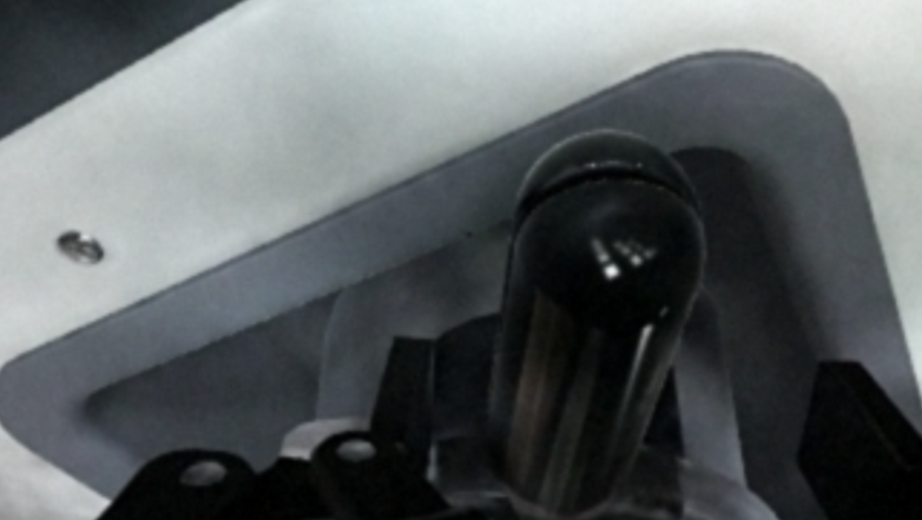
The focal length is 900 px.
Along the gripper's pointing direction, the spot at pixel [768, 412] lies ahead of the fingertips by 5.1 in.
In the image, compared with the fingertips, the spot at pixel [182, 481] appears lower.
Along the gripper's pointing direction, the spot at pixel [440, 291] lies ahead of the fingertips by 2.2 in.
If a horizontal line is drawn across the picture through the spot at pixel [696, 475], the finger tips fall above it.
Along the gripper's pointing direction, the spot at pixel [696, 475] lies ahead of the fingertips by 0.4 in.
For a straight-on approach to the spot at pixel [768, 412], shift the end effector 3.0 in right and 3.0 in down.
